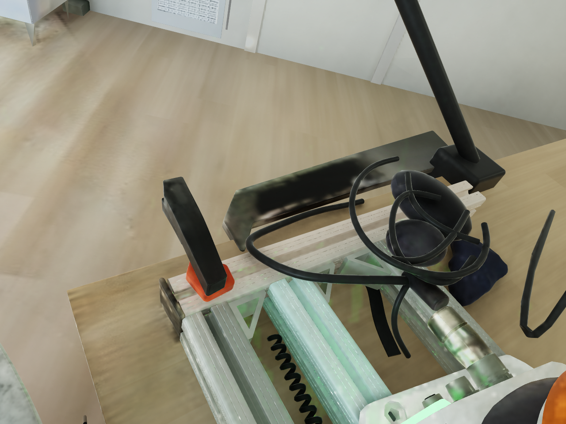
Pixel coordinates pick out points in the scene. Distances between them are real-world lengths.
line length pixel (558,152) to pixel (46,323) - 1.231 metres.
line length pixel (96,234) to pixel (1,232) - 0.255 metres.
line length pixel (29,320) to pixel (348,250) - 0.969 metres.
